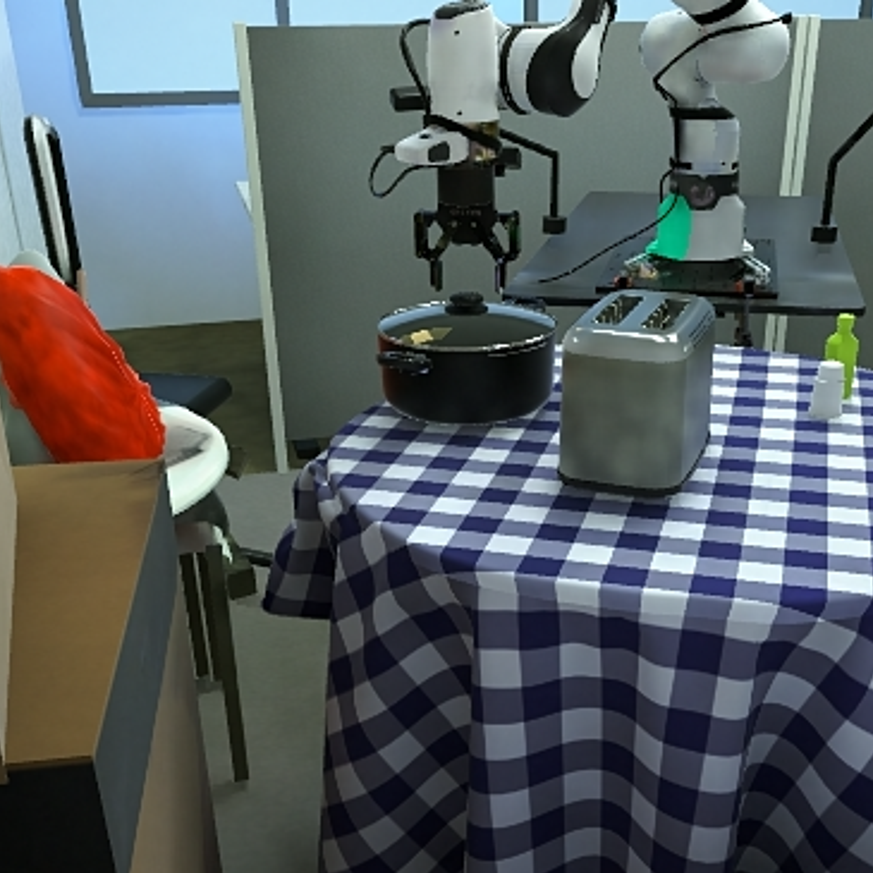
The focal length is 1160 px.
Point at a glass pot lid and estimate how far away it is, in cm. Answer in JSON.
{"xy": [438, 321], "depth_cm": 152.4}
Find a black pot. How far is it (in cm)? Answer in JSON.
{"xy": [450, 383], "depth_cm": 148.8}
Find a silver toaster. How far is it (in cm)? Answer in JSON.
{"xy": [635, 403], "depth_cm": 126.4}
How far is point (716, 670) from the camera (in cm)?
112.7
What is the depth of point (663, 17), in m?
1.894
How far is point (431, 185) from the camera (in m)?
3.230
